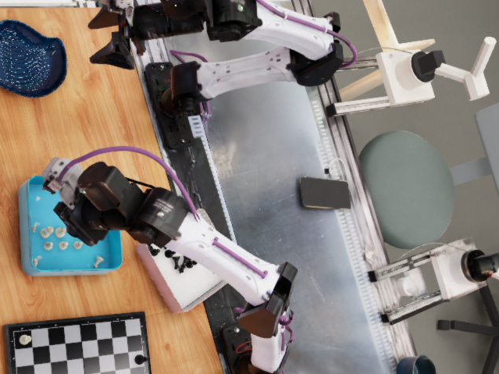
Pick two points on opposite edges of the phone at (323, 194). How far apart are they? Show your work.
Real size ≈ 8.2 cm
Edges: (323, 209), (325, 178)
Size in the image = √((325 − 323)² + (209 − 178)²) = 31 px
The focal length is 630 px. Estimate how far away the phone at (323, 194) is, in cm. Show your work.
Depth = focal length × real size / size in the image = 630 × 8.2 / 31 = 166.6 cm
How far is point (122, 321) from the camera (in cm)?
127.1
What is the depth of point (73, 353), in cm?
120.5
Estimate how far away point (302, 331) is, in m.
1.52
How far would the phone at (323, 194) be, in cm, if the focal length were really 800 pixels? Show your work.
Depth = focal length × real size / size in the image = 800 × 8.2 / 31 = 211.6 cm
